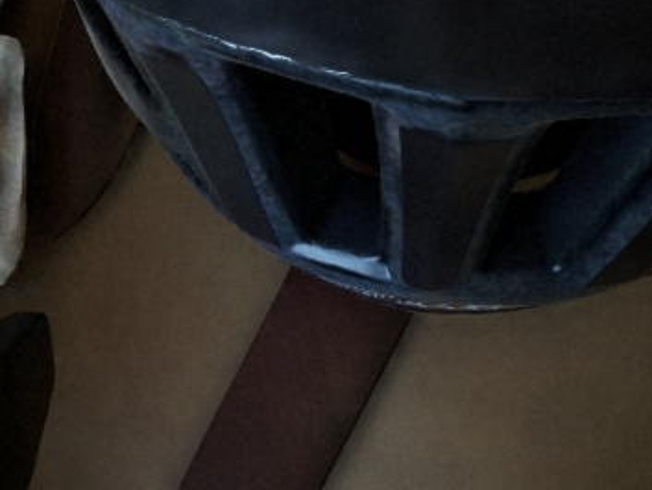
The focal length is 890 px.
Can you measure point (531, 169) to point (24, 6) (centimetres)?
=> 19.2 cm
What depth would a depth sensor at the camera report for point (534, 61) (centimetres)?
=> 13.1 cm
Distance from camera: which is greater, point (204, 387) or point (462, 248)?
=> point (204, 387)
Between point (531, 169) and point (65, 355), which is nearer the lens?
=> point (531, 169)
